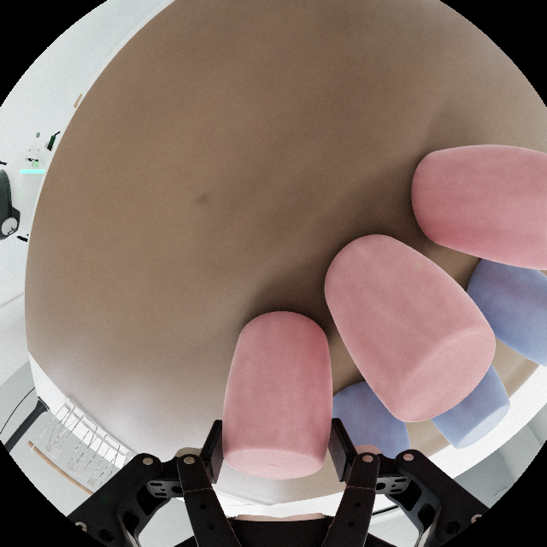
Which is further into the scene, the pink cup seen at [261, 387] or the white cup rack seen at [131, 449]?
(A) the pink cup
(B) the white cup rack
B
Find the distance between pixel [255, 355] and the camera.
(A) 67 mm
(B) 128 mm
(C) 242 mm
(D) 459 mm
B
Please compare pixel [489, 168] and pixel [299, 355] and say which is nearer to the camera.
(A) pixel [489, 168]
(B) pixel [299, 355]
A
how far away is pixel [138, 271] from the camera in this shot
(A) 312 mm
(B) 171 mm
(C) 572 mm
B
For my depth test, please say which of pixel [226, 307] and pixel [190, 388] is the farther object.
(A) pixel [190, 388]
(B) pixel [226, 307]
A
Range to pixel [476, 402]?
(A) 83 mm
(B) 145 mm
A
